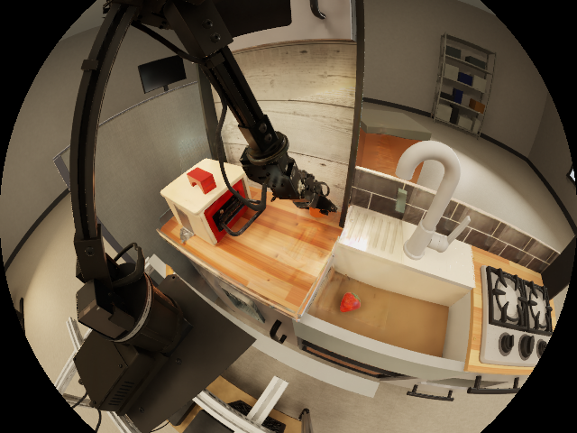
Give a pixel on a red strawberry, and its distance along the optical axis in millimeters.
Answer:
(347, 303), 355 millimeters

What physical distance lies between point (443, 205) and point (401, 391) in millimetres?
757

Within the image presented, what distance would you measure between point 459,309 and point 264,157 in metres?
0.472

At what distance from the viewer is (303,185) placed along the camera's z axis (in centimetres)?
26.2

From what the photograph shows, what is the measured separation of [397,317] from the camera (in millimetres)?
346

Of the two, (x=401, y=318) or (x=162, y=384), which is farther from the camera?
(x=401, y=318)

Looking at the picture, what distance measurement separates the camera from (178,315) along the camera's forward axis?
20.4 cm

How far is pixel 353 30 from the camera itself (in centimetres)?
16.9

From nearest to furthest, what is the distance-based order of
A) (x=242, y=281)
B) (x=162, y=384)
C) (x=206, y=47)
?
(x=206, y=47) → (x=162, y=384) → (x=242, y=281)

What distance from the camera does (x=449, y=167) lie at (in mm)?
204

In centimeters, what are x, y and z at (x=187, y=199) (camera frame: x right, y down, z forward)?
(-19.2, -3.2, 34.2)

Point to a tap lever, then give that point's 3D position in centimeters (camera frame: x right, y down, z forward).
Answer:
(444,241), at (28.3, 4.5, 28.4)

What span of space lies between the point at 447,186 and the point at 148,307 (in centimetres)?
40.0

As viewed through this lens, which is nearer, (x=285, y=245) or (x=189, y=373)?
(x=189, y=373)

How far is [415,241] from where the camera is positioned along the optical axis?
31.3 cm

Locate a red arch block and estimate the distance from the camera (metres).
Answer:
[209,181], 0.342 metres

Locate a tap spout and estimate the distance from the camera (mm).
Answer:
(439, 149), 196 mm

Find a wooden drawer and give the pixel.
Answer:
[217, 222]

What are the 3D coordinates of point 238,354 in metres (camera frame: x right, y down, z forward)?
(-0.059, 0.161, 0.190)

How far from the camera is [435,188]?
4.325ft

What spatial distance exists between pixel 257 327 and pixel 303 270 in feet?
1.856

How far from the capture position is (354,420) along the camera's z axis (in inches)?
16.48
